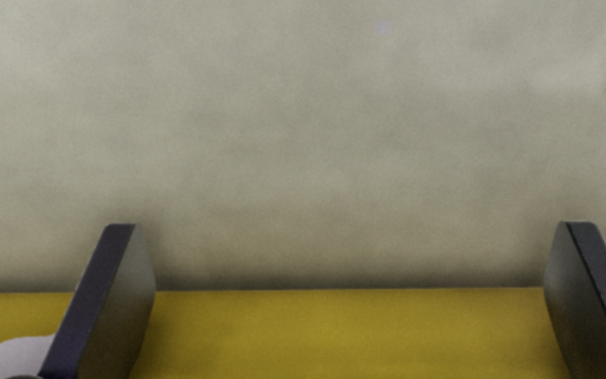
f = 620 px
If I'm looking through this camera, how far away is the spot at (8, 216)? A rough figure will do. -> 0.15 meters
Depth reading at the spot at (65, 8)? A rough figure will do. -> 0.13 meters
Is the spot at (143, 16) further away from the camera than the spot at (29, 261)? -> no
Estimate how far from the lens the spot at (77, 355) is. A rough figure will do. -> 0.10 meters
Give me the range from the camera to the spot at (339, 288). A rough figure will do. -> 0.16 meters
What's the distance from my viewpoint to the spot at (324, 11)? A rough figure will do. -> 0.13 meters
